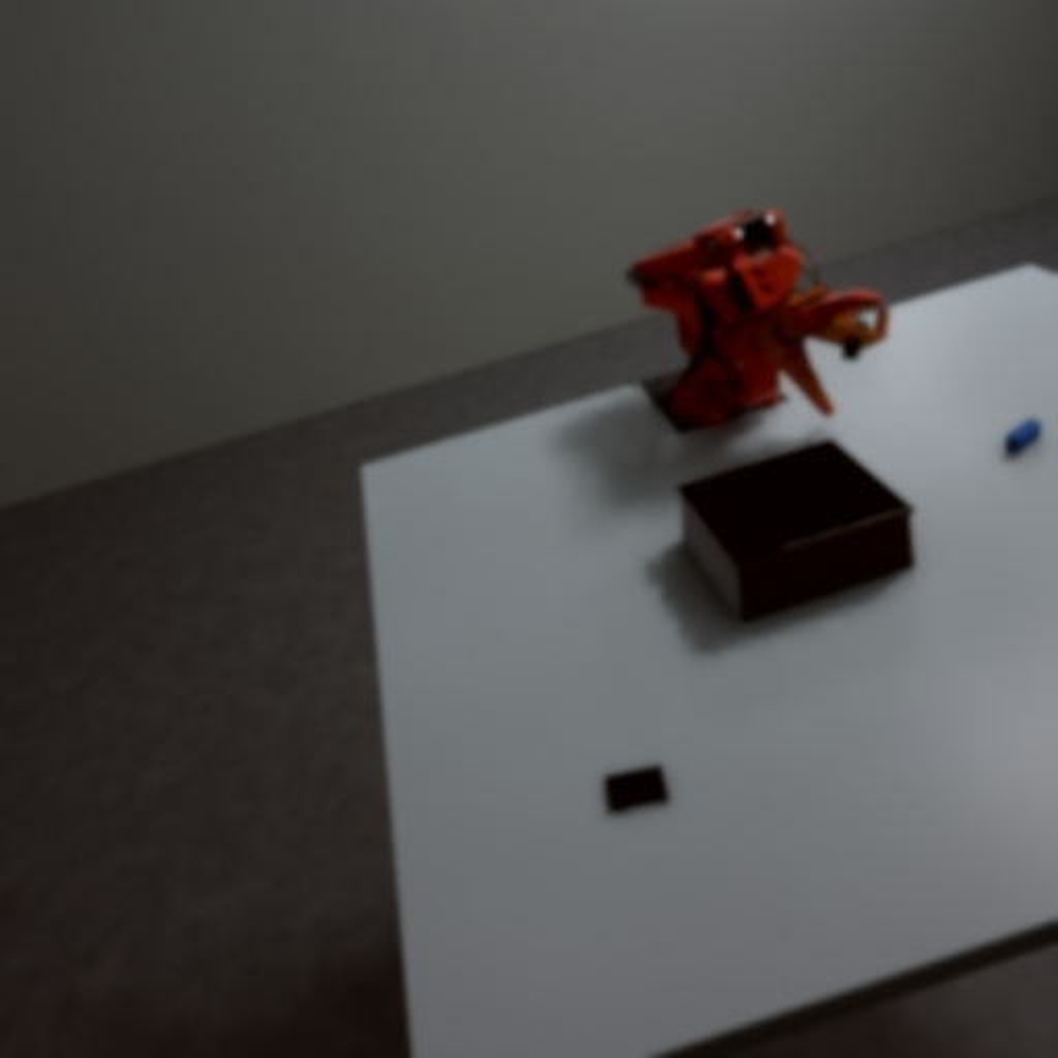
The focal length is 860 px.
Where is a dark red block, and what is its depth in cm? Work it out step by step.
Location: (856, 519)
Opposite edges: (696, 559), (897, 493)
Apparent size = sqrt((897 - 696)^2 + (559 - 493)^2) = 212 px
Actual size ≈ 14.9 cm
Depth = focal length * actual size / apparent size = 860 * 14.9 / 212 = 60.4 cm
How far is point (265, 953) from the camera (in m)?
1.31
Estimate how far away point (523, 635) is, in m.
0.65
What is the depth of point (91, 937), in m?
1.41
